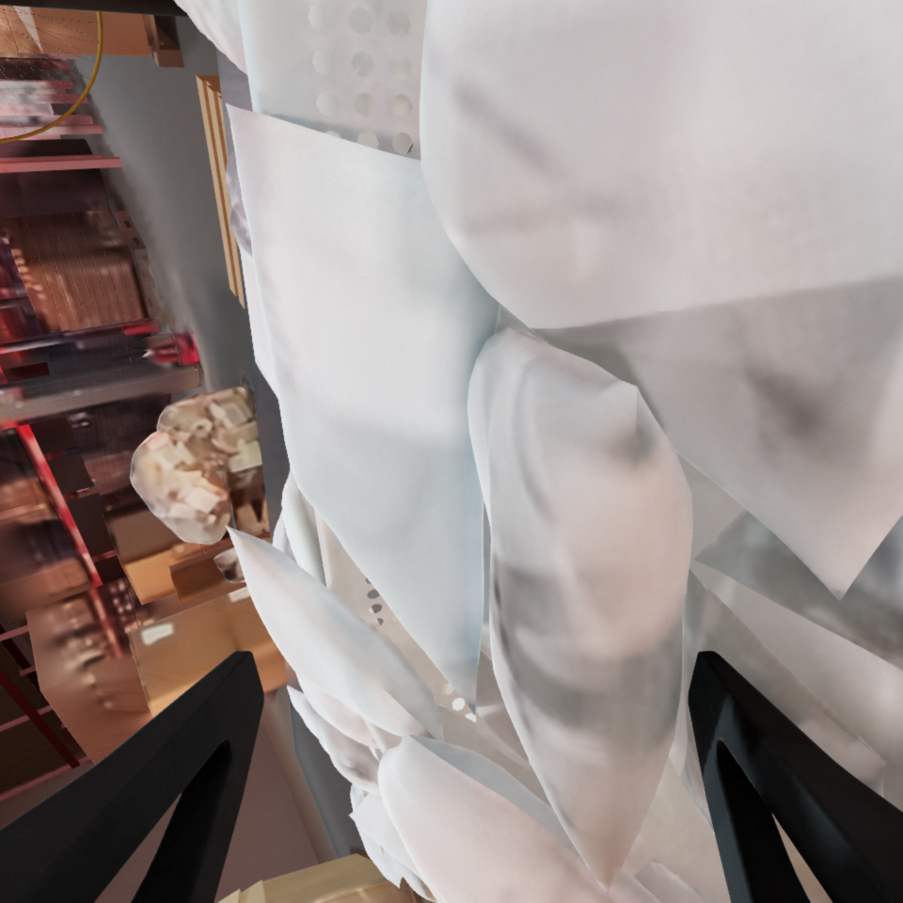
From the jaws, how far left or right is the point at <376, 49>? Use meters.
=> 0.036 metres left.
What planar nudge makes the fingers point straight at the point at <589, 189>? Use meters.
=> 0.017 metres right, 0.084 metres up.
The point at <310, 635>: still ahead of the fingertips after they advance 0.2 metres in the direction they face? (yes/no)
=> No.
Is the point at <310, 635> rightward of where the gripper currently is? (yes/no)
=> No.
How far does the arm still need to advance before the fingertips are even with the point at <376, 49>? Use meters.
=> 0.164 metres.
If the hand keeps moving straight where it points, how far until the fingertips are level with the point at <589, 189>? Use meters.
=> 0.015 metres.
Up or down from the gripper's aim in the wrist cam: how far to the point at <376, 49>? Use meters.
=> 0.109 metres up.
